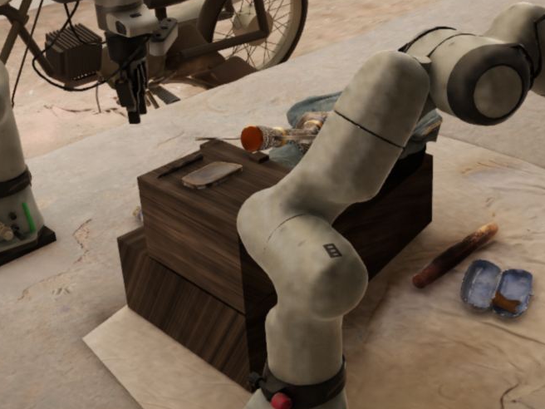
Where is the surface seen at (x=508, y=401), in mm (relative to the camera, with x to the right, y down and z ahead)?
(382, 320, 1550)

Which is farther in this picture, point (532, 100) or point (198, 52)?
point (198, 52)

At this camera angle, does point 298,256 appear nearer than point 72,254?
Yes

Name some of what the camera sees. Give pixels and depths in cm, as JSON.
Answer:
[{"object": "ornate ewer", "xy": [310, 123], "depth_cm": 178.7}, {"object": "grey whetstone", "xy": [226, 171], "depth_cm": 160.3}, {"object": "brown wooden stick", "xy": [481, 236], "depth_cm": 194.2}, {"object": "blue open glasses case", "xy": [484, 291], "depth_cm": 181.5}]

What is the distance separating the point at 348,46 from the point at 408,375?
1655mm

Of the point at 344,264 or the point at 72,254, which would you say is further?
the point at 72,254

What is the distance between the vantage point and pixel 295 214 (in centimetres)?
128.2

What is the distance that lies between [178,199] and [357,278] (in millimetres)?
445

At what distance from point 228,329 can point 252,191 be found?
23.7cm

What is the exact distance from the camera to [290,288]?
1.23 m

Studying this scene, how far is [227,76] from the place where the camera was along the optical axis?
3522mm

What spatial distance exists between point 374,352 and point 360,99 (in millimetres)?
610

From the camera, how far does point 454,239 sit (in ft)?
6.53

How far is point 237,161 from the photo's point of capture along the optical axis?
1654 mm

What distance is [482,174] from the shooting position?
223.3 centimetres

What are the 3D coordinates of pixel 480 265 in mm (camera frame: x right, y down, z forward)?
(409, 120, 1868)

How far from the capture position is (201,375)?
1.65 metres

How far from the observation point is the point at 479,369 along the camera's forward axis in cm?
162.5
